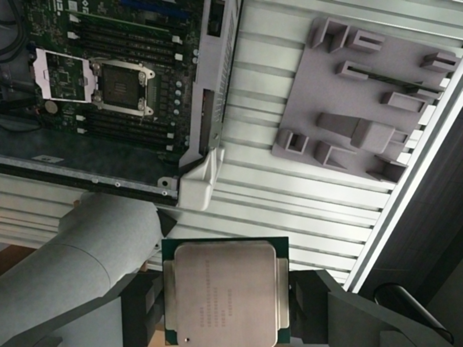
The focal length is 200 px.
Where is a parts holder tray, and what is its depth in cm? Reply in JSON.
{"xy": [330, 104], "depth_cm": 31.8}
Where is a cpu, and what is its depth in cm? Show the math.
Pixel: (235, 282)
Endpoints: (163, 294), (289, 291)
Apparent size = √((289 − 163)² + (294 − 291)²) = 126 px
Physical size ≈ 5.1 cm
Depth = focal length × physical size / apparent size = 200 × 5.1 / 126 = 8.1 cm
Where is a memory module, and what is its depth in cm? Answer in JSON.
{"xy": [379, 77], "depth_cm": 28.4}
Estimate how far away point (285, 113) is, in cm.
32.6
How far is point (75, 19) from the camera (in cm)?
27.0
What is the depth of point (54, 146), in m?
0.280
